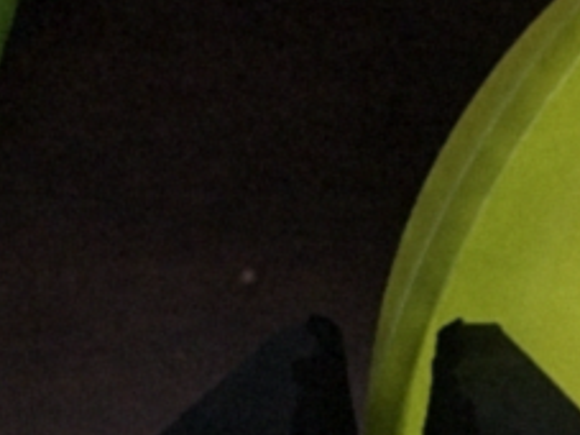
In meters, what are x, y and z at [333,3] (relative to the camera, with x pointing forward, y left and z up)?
(0.140, -0.006, 0.028)

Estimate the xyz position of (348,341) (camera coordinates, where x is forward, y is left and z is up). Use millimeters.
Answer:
(149, -8, -17)

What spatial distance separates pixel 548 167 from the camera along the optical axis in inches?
4.16

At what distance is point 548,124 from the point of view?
0.10 meters

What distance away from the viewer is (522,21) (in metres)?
0.14

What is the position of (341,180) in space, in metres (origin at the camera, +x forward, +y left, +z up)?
(0.145, -0.007, 0.005)

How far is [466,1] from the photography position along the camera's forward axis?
142mm

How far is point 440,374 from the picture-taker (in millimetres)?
68

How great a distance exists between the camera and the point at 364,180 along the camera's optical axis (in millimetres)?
145

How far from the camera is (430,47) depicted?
14.2 centimetres

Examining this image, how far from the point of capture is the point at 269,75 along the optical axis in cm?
14.1

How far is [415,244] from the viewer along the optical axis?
74mm
